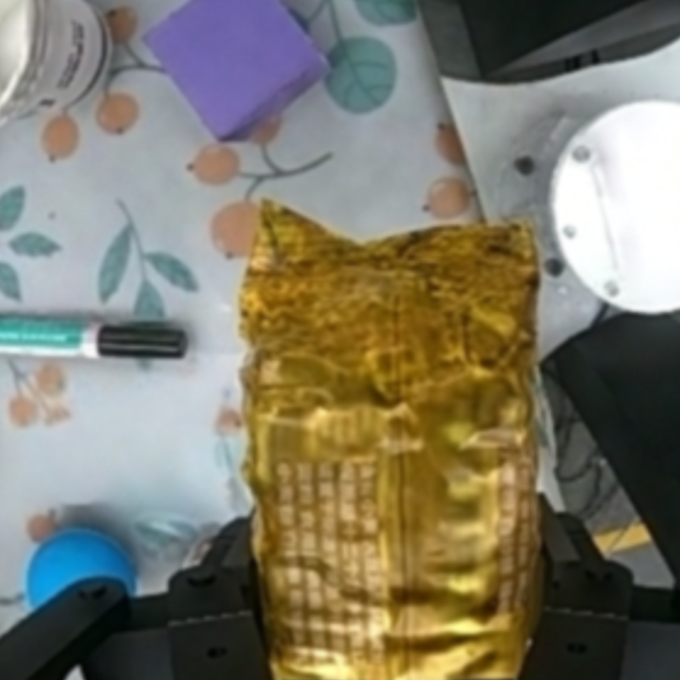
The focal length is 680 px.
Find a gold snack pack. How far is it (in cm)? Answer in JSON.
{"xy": [340, 422], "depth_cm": 11.0}
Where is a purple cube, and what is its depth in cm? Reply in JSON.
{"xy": [225, 69], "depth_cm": 22.5}
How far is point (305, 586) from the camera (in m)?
0.116
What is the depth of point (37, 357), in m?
0.317
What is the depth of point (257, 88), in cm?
22.9
